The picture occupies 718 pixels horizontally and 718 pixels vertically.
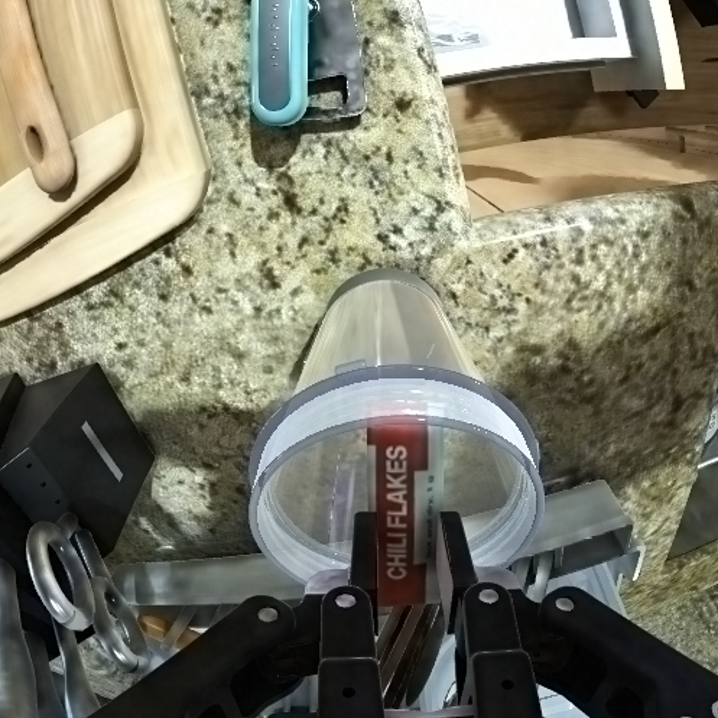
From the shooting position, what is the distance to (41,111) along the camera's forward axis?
0.531 feet

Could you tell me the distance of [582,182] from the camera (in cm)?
41.4

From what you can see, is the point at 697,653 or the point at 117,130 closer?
the point at 117,130

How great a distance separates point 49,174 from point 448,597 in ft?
0.838

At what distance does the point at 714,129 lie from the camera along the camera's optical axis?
47.0 centimetres

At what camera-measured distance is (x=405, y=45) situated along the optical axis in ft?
0.631

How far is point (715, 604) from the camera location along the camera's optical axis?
0.455m

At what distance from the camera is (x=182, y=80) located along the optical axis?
193 mm

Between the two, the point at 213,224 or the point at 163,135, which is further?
the point at 213,224

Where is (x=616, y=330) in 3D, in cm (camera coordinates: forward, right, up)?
(27.1, 17.7, 2.0)

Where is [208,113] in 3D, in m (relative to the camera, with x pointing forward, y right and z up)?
(0.211, -0.084, 0.135)

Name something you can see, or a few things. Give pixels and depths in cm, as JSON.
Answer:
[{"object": "wooden spoon", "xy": [16, 22], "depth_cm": 13.3}, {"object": "teal utensil", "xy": [292, 3], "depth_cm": 14.7}]

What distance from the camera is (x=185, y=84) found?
0.643 feet

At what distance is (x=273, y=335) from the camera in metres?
0.280

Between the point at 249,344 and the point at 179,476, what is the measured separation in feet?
0.486

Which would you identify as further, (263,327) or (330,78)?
(263,327)

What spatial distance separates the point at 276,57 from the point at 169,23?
86 millimetres

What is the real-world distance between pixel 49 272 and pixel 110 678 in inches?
18.66
